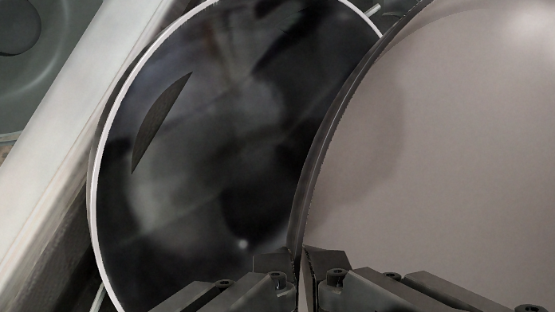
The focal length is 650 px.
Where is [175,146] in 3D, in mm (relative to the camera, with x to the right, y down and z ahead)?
(-62, -6, 399)

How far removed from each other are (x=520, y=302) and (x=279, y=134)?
197 mm

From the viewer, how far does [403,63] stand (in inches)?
10.37

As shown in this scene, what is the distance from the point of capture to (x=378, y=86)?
0.848 feet

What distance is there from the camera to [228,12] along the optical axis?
14.77 inches

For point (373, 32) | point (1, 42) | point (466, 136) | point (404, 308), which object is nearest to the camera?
point (404, 308)

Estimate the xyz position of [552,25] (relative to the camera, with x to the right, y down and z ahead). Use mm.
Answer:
(124, -59, 293)

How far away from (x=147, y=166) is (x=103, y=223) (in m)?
0.04

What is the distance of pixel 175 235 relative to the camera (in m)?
0.41

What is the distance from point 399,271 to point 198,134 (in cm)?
17.8

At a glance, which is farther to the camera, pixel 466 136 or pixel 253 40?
pixel 253 40

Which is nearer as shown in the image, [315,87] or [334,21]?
[334,21]

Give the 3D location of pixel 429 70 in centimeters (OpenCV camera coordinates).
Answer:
(6.4, -3.6, 27.3)

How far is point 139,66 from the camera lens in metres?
0.30

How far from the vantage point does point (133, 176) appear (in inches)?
15.18

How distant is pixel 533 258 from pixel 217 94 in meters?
0.21

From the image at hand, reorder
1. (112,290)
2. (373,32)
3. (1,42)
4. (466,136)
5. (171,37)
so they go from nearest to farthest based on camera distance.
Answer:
(466,136) < (112,290) < (171,37) < (373,32) < (1,42)

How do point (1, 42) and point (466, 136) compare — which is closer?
point (466, 136)

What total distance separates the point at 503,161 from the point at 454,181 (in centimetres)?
3.1

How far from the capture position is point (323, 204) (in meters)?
0.25

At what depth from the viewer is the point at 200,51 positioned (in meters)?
0.39

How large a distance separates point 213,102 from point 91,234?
0.13 m

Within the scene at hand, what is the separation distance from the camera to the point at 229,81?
0.41m
